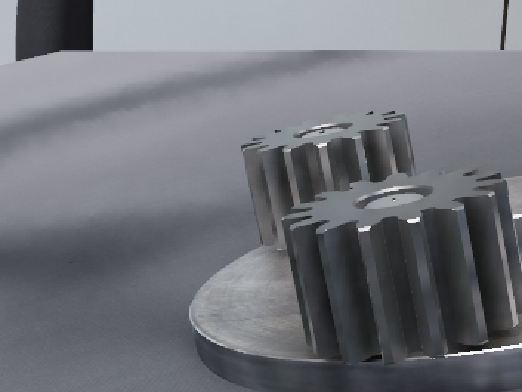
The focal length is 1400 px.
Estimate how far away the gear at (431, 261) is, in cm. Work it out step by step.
True span: about 4.1 cm
Endpoints: (295, 289), (517, 245)
Span in the image = sqrt((517 - 295)^2 + (289 - 245)^2) = 226 px
Distance from the camera = focal length * true span / span in the image = 1400 * 4.1 / 226 = 25.4 cm
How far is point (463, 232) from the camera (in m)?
0.243
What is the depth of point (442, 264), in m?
0.248
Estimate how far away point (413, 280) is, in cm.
24.3
